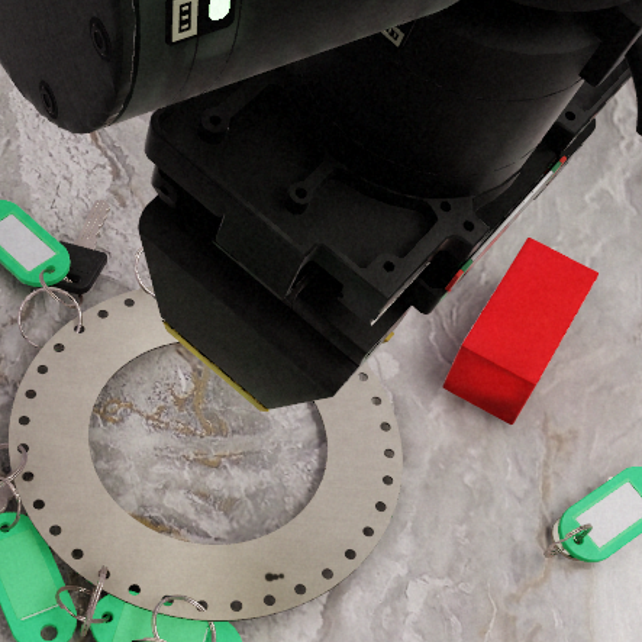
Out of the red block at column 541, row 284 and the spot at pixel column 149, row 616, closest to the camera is the spot at pixel column 149, row 616.
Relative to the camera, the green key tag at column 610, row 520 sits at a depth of 16.8 inches.
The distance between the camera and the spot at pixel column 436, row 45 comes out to 8.3 inches.
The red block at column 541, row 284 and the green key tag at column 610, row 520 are 3.5 inches apart.
